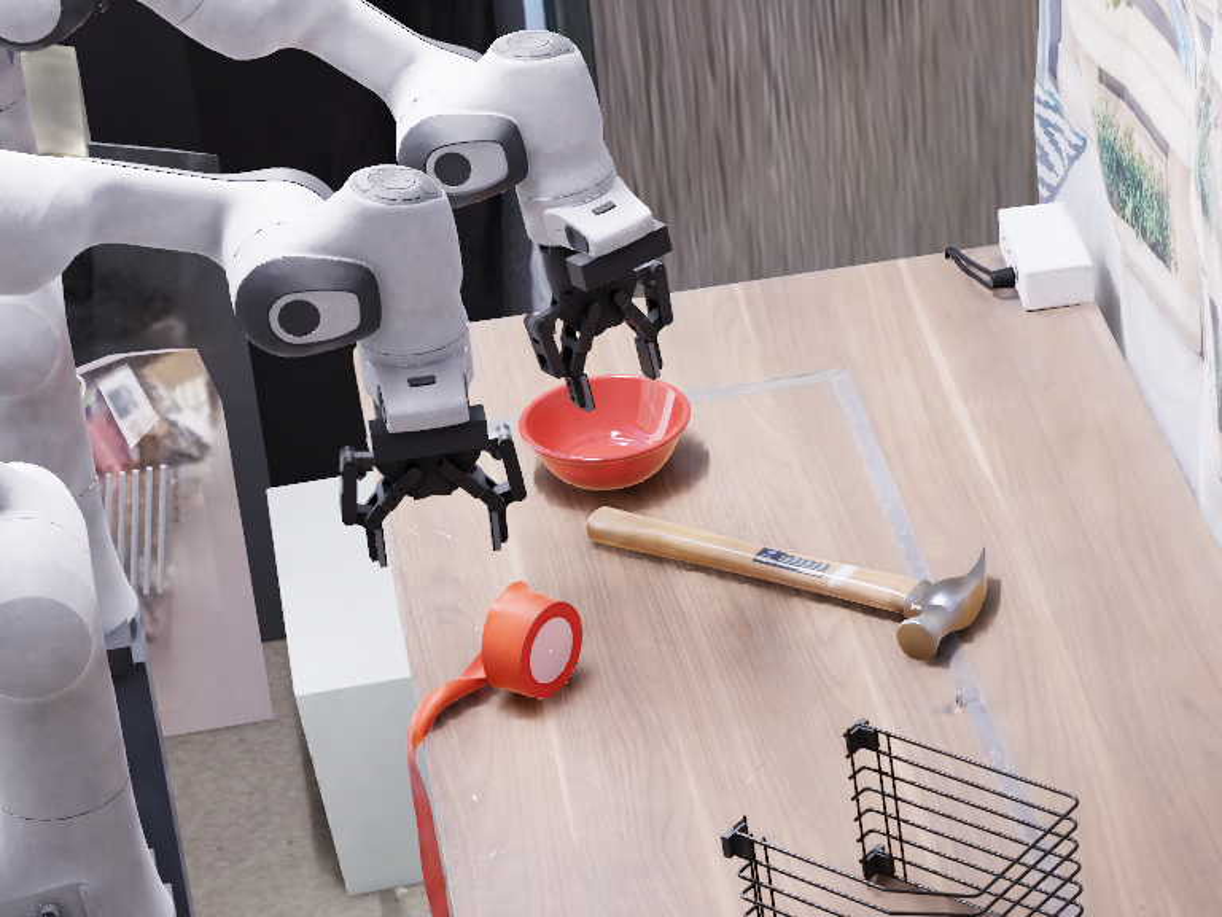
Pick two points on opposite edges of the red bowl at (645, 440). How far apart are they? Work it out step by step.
Physical size ≈ 15.7 cm
Edge pixels: (518, 432), (682, 432)
Apparent size = 682 - 518 = 164 px
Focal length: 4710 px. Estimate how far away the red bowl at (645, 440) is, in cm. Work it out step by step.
Depth = focal length * physical size / apparent size = 4710 * 15.7 / 164 = 450.9 cm
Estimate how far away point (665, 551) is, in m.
4.316
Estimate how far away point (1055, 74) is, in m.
4.883
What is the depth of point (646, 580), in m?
4.301
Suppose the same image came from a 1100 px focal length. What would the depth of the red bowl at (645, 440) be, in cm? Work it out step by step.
Depth = focal length * physical size / apparent size = 1100 * 15.7 / 164 = 105.3 cm
